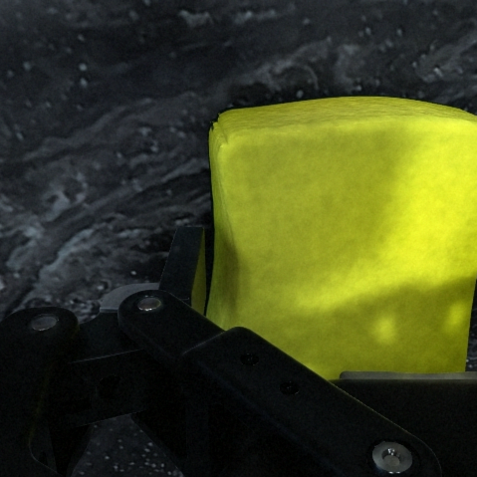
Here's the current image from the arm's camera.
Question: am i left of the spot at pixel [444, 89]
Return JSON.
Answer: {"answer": true}

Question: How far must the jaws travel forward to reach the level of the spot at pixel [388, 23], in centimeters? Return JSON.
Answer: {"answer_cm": 1.0}

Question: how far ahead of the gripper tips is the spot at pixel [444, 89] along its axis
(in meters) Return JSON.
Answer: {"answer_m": 0.012}

